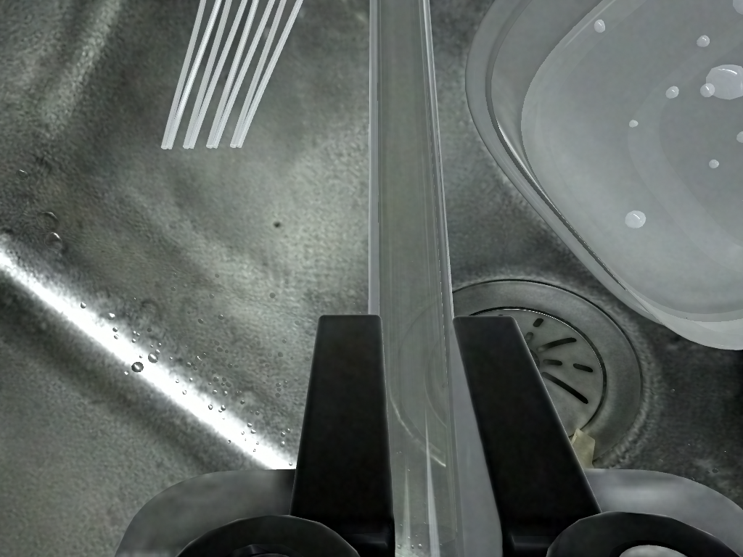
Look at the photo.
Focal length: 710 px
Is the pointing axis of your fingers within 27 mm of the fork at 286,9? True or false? false
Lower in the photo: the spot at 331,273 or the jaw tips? The jaw tips are lower in the photo.
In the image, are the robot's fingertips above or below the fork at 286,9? In the image, the robot's fingertips are below the fork at 286,9.
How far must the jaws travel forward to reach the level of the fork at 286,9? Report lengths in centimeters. That'd be 7.3 cm.
